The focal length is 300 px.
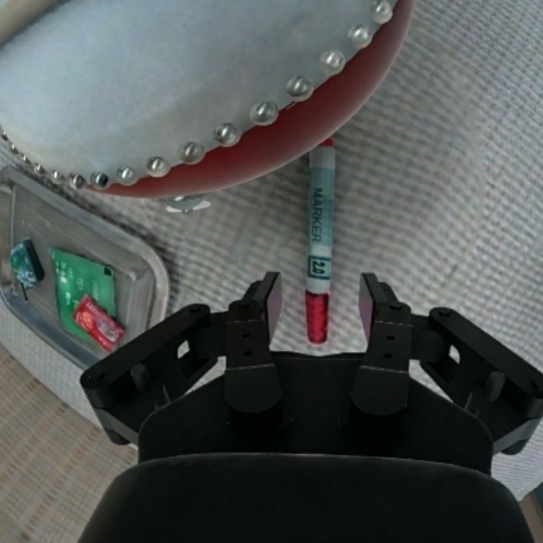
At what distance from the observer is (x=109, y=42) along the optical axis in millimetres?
66

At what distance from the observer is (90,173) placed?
0.307 ft

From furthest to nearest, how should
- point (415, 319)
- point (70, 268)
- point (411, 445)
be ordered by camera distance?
point (70, 268)
point (415, 319)
point (411, 445)

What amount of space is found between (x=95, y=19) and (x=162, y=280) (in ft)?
0.604

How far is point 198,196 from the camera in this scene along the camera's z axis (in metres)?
0.135

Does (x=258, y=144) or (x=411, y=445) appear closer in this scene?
(x=411, y=445)

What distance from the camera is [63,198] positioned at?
21.7 centimetres

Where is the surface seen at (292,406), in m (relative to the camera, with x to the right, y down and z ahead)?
(0.004, 0.032, 0.066)

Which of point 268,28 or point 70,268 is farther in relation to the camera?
point 70,268

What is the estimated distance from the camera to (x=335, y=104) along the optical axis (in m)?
0.092

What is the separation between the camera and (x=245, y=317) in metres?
0.107

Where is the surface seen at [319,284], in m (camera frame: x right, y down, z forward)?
(0.033, 0.009, 0.205)

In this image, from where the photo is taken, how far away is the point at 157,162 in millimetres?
88

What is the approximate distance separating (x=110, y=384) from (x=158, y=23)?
0.104m

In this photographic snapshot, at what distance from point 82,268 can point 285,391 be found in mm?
260

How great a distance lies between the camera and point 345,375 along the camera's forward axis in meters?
0.075

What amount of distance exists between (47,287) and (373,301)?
13.50 inches

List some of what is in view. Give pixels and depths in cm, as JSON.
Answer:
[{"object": "marker pen", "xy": [316, 270], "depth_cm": 20.2}, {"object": "small red packet", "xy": [83, 316], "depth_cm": 25.7}, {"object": "green packet", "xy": [90, 281], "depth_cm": 25.3}]
